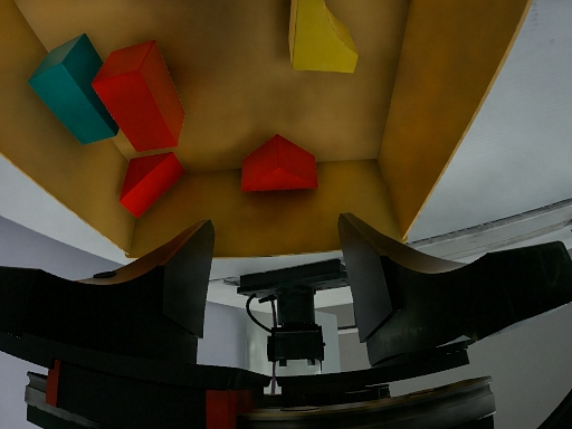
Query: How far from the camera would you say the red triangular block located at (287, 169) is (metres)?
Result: From the lens, the red triangular block located at (287, 169) is about 0.166 metres away.
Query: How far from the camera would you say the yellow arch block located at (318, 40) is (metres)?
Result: From the lens, the yellow arch block located at (318, 40) is about 0.090 metres away.
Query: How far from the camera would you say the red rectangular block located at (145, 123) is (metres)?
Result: From the lens, the red rectangular block located at (145, 123) is about 0.121 metres away.
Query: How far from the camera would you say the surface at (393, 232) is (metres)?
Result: From the lens, the surface at (393, 232) is about 0.172 metres away.
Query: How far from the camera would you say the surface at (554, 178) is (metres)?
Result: From the lens, the surface at (554, 178) is about 0.224 metres away.
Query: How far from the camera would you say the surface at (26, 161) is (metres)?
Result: From the lens, the surface at (26, 161) is about 0.091 metres away.
